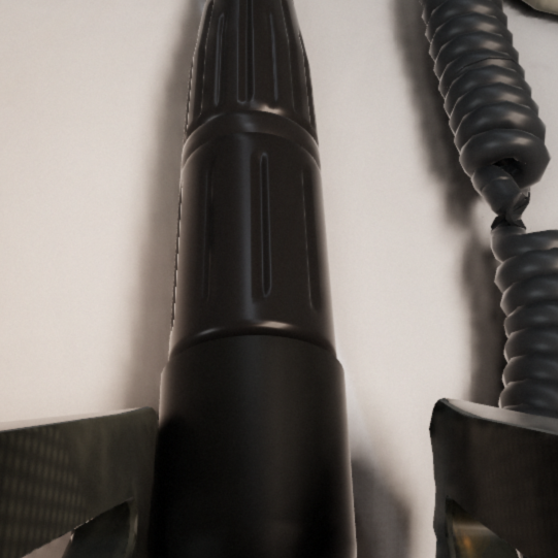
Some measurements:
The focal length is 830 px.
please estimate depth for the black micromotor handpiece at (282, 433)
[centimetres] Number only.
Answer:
9.7
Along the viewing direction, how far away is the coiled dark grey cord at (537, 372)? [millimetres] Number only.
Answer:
112
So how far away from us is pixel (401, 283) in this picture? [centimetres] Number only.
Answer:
13.6
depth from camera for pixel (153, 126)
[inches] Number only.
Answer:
6.2
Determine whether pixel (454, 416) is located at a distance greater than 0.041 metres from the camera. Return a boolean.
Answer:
true
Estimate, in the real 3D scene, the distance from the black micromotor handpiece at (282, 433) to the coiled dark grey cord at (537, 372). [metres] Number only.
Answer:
0.039
